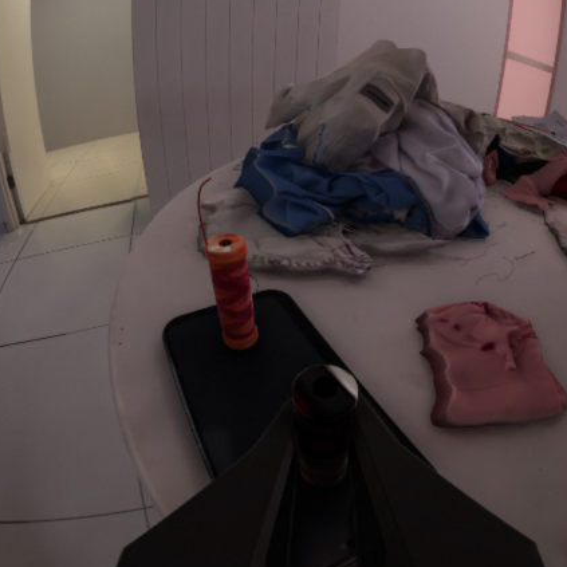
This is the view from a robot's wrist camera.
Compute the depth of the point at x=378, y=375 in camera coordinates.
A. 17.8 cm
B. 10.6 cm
A
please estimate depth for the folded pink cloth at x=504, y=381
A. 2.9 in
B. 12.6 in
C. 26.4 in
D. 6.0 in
D
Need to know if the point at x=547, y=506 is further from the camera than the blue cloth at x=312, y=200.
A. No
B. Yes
A
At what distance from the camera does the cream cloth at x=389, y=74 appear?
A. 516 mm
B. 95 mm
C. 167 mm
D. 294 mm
D
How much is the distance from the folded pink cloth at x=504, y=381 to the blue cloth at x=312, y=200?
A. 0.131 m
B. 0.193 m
B
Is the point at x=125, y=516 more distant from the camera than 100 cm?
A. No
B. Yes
A
